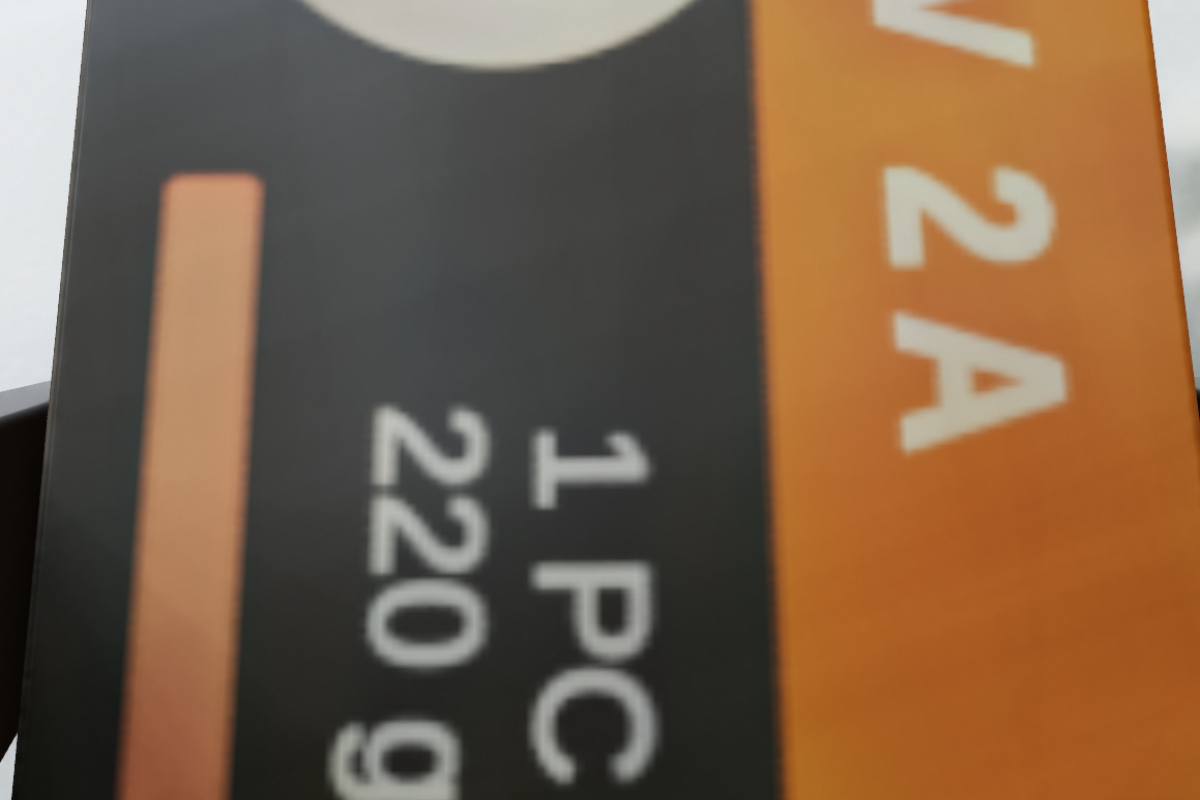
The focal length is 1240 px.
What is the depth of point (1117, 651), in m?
0.078
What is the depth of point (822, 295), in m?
0.084
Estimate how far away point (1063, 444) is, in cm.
8.1
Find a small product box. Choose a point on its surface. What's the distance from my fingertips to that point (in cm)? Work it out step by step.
Where the fingertips would meet: pixel (633, 442), depth ~ 10.6 cm
Small product box: pixel (773, 106), depth ~ 8.7 cm
Ahead = object depth - fingertip depth = 8.7 - 10.6 = -1.9 cm
Right of the fingertips ~ 0.9 cm
Down from the fingertips ~ -2.5 cm
Straight-line distance = sqrt(ahead**2 + right**2 + down**2) = sqrt((-1.9)**2 + 0.9**2 + (-2.5)**2) = 3.3 cm
